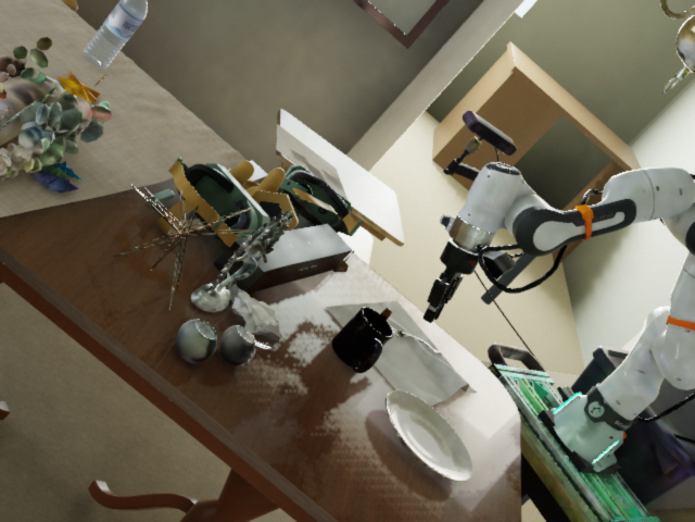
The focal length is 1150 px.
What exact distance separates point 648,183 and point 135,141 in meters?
1.049

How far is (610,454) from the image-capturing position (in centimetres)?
280.7

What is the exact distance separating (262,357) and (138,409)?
1.185m

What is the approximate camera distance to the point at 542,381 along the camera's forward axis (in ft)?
9.724

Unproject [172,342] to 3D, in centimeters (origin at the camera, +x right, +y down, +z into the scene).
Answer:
(-28.1, 13.0, 184.9)

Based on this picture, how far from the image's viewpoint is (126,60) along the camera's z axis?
102.80 inches

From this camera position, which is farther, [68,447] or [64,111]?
[68,447]

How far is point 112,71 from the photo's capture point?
8.232 feet

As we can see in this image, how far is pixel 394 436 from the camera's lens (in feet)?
7.056

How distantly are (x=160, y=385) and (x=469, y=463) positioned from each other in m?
0.724

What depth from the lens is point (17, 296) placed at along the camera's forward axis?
10.204ft

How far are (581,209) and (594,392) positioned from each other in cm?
58.6

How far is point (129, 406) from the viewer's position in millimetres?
3092

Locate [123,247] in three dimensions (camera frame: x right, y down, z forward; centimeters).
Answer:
(-38.3, -2.3, 196.8)

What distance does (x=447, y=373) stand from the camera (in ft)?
8.222

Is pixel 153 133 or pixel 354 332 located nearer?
pixel 354 332

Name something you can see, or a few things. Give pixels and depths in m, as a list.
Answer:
- dark blue crumpled decoration (48, 179): 1.928 m
- artificial foliage arrangement (33, 99): 1.962 m
- white plate (422, 445): 2.164 m
- ornament (217, 296): 2.012 m
- table (367, 196): 3.532 m
- water bottle (123, 17): 2.414 m

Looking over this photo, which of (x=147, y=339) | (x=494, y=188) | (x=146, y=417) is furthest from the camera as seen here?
(x=146, y=417)
